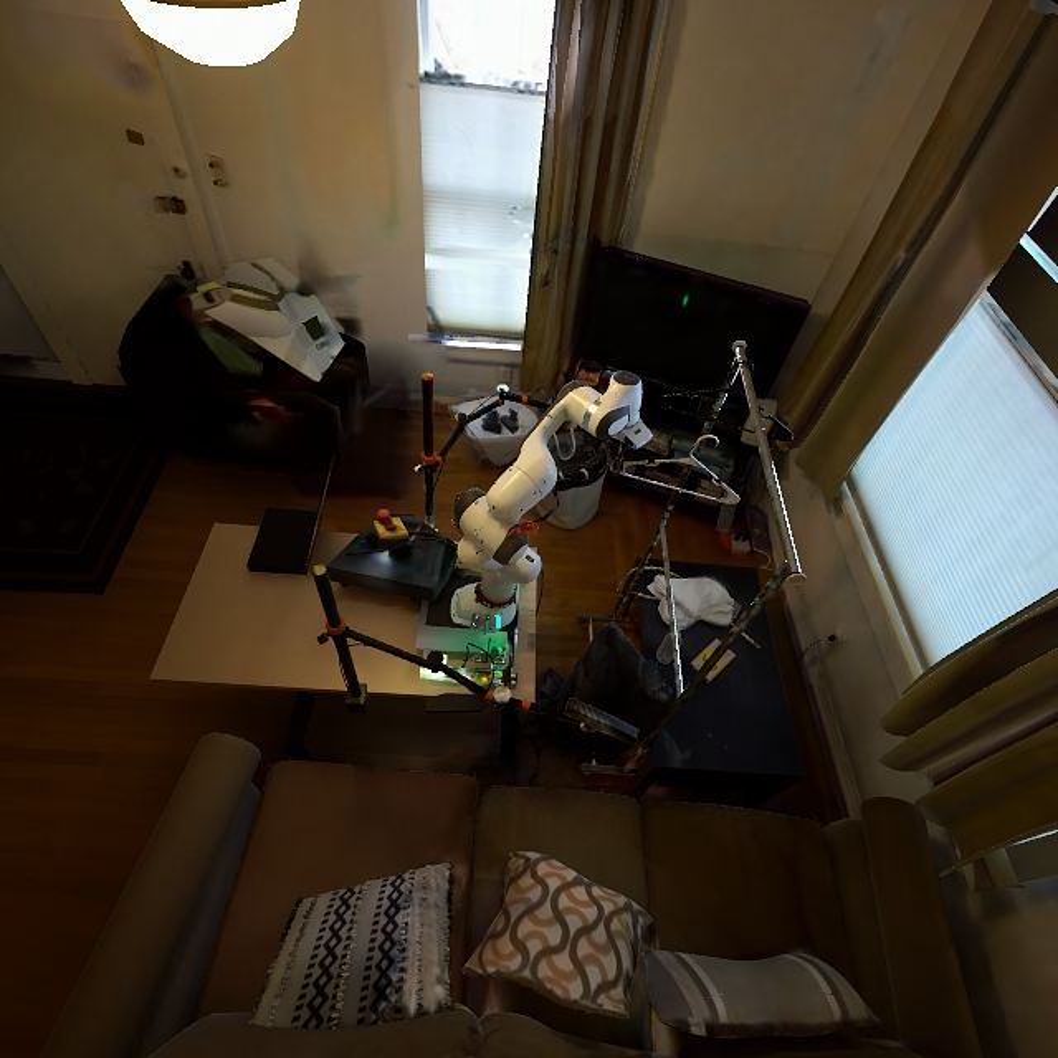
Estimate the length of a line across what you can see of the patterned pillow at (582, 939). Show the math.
True span ≈ 40.7 cm
Opposite edges: (499, 912), (638, 958)
Apparent span = sqrt((638 - 499)^2 + (958 - 912)^2) = 146 px
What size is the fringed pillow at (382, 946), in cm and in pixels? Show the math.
True span ≈ 46.4 cm
Opposite edges: (271, 965), (451, 936)
Apparent span = sqrt((451 - 271)^2 + (965 - 936)^2) = 182 px
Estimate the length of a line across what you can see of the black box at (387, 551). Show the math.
True span ≈ 37.7 cm
Opposite edges: (347, 544), (456, 565)
Apparent span = sqrt((456 - 347)^2 + (565 - 544)^2) = 111 px
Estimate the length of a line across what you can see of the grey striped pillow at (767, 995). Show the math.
True span ≈ 59.6 cm
Opposite edges: (648, 992), (862, 999)
Apparent span = sqrt((862 - 648)^2 + (999 - 992)^2) = 214 px
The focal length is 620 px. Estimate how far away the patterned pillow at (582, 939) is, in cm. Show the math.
Distance = focal length * true span / apparent span = 620 * 40.7 / 146 = 172.8 cm
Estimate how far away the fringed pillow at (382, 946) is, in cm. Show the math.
Distance = focal length * true span / apparent span = 620 * 46.4 / 182 = 158.1 cm
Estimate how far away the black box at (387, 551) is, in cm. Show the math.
Distance = focal length * true span / apparent span = 620 * 37.7 / 111 = 210.6 cm
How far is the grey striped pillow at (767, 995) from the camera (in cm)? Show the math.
Distance = focal length * true span / apparent span = 620 * 59.6 / 214 = 172.7 cm
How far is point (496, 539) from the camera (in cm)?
150.5
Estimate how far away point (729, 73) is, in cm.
242.8
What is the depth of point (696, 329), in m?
2.928
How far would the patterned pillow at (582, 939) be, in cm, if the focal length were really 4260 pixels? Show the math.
Distance = focal length * true span / apparent span = 4260 * 40.7 / 146 = 1187.5 cm
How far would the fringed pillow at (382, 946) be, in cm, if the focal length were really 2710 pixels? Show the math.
Distance = focal length * true span / apparent span = 2710 * 46.4 / 182 = 690.9 cm
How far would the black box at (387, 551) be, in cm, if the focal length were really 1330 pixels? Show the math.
Distance = focal length * true span / apparent span = 1330 * 37.7 / 111 = 451.7 cm
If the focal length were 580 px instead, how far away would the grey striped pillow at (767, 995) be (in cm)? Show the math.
Distance = focal length * true span / apparent span = 580 * 59.6 / 214 = 161.5 cm
